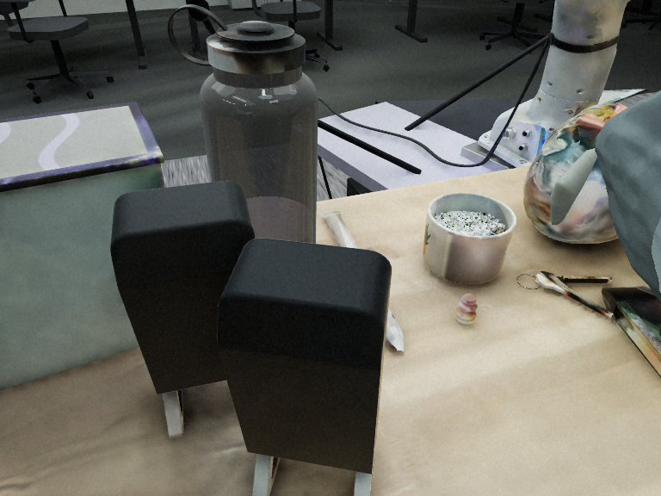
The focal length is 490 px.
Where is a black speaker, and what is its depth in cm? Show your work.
Location: (300, 385)
Opposite edges: (222, 363), (381, 378)
Apparent size = √((381 - 222)² + (378 - 363)²) = 160 px
Physical size ≈ 6.9 cm
Distance = focal length · physical size / apparent size = 490 · 6.9 / 160 = 21.1 cm
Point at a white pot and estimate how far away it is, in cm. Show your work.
Location: (468, 239)
Opposite edges: (425, 231), (509, 245)
Apparent size = √((509 - 425)² + (245 - 231)²) = 85 px
Physical size ≈ 7.5 cm
Distance = focal length · physical size / apparent size = 490 · 7.5 / 85 = 43.2 cm
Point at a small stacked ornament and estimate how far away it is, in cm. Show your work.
Location: (460, 314)
Opposite edges: (464, 325), (468, 293)
Apparent size = √((468 - 464)² + (325 - 293)²) = 32 px
Physical size ≈ 2.7 cm
Distance = focal length · physical size / apparent size = 490 · 2.7 / 32 = 41.3 cm
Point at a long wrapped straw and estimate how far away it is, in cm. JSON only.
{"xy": [337, 226], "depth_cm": 50.8}
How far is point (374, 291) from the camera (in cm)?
19.2
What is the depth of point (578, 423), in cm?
33.3
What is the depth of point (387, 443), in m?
0.319
